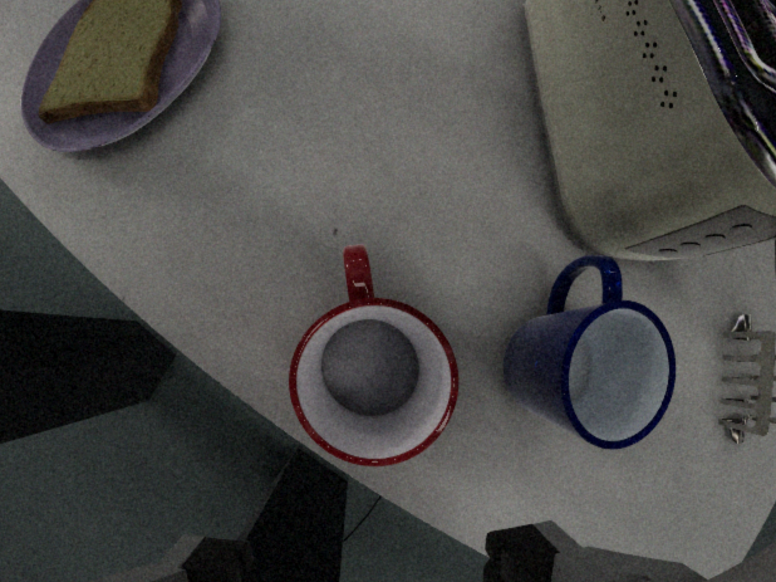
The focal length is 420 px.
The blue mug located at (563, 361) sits 17.9 cm from the camera.
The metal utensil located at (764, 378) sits 21.9 cm from the camera.
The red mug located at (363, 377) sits 26.3 cm from the camera.
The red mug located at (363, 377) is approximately 7.0 cm in width.
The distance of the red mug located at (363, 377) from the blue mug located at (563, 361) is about 12.7 cm.
